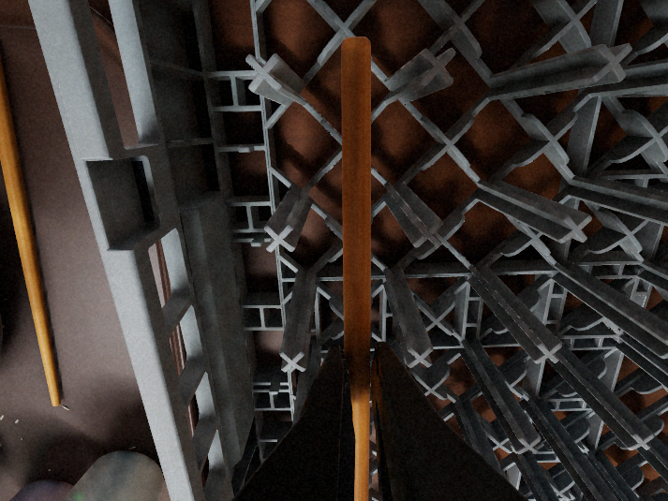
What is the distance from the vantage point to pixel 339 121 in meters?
0.197

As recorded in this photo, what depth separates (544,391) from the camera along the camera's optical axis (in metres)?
0.246

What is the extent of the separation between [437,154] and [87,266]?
0.227 metres

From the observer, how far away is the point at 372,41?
18.3 centimetres

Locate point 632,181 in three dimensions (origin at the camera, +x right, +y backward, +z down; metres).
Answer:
(0.175, -0.196, -0.041)

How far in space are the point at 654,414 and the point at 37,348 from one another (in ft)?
1.476

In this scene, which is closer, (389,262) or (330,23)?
(330,23)

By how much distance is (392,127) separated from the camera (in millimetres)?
198

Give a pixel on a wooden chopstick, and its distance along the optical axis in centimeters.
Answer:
[358, 252], 7.3 centimeters

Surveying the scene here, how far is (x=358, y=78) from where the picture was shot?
58mm

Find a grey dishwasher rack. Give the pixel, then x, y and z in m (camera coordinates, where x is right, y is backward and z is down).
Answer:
[199, 239], at (-0.064, -0.166, -0.005)

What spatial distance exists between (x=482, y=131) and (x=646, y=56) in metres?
0.094

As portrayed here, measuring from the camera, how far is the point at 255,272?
0.232 meters

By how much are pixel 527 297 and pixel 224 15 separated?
23.9cm

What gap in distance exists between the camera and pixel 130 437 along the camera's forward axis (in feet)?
0.921

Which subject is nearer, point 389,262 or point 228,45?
point 228,45

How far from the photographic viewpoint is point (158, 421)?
0.471 ft

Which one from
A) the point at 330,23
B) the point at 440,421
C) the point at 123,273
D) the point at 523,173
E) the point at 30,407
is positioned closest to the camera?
the point at 440,421

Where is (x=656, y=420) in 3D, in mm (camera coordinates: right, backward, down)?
(236, -247, 124)
